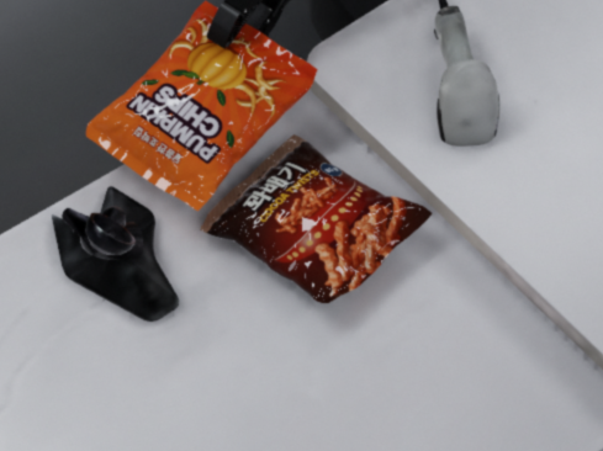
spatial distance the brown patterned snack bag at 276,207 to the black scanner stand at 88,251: 0.21 metres.
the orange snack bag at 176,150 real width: 0.15 metres.
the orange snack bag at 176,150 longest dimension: 0.21 metres.
